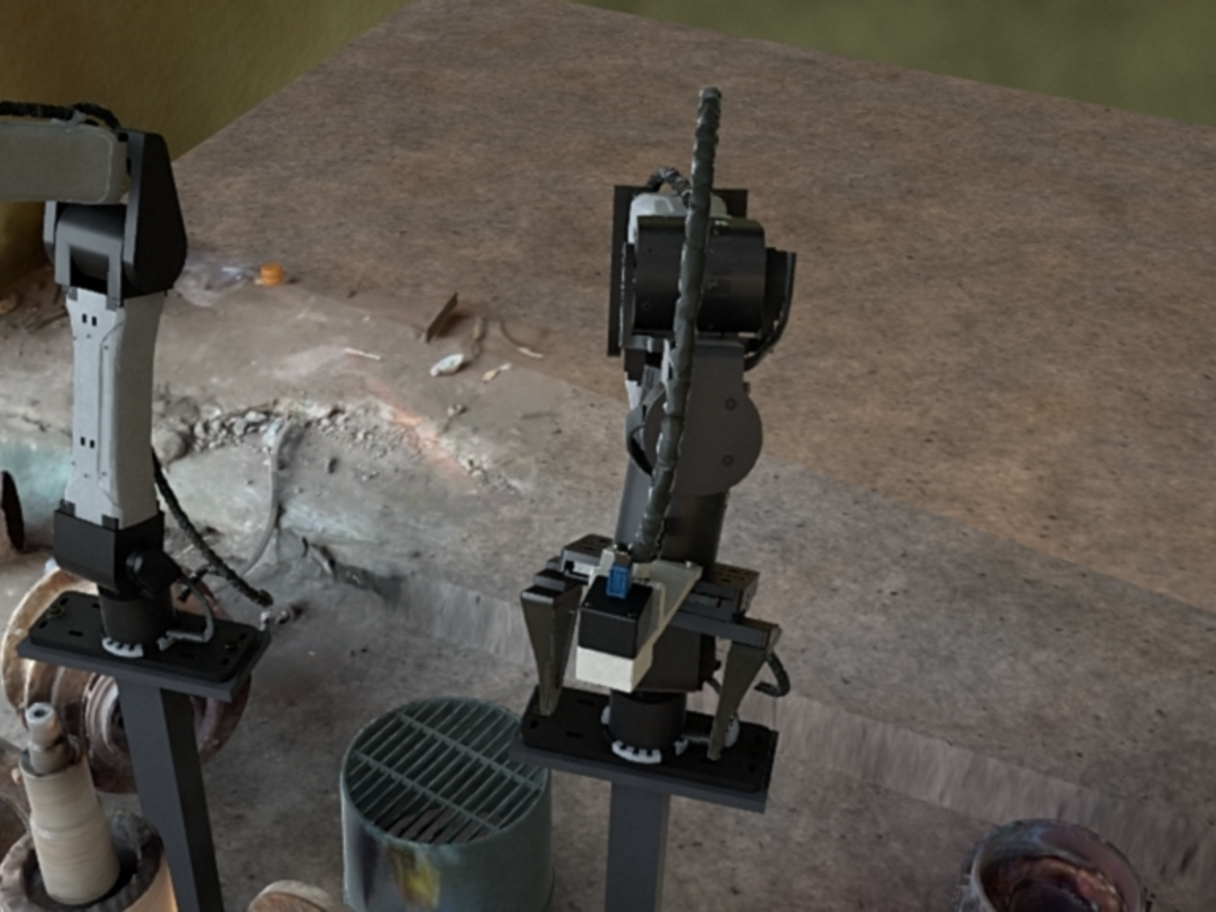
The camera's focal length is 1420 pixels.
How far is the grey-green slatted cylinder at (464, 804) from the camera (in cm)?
141.3
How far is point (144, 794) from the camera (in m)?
1.362
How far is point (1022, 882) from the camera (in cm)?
137.9
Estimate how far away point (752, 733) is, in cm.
116.5
